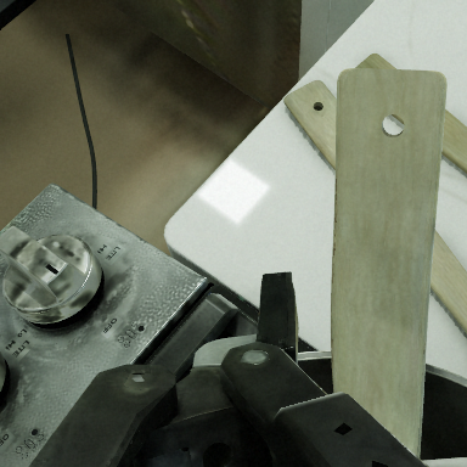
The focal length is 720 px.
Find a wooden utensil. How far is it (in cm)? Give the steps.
Pixel: (373, 223)
Opposite edges: (332, 258), (431, 264)
Apparent size = √((431 - 332)² + (264 - 258)²) = 99 px
Real size ≈ 2.8 cm
Depth = focal length × real size / apparent size = 720 × 2.8 / 99 = 20.4 cm
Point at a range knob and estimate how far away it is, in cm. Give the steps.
Pixel: (40, 296)
Opposite edges: (3, 274), (100, 274)
Apparent size = 100 - 3 = 97 px
Real size ≈ 5.2 cm
Depth = focal length × real size / apparent size = 720 × 5.2 / 97 = 38.6 cm
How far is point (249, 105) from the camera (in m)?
1.539
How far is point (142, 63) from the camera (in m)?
1.572
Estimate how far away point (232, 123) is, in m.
1.518
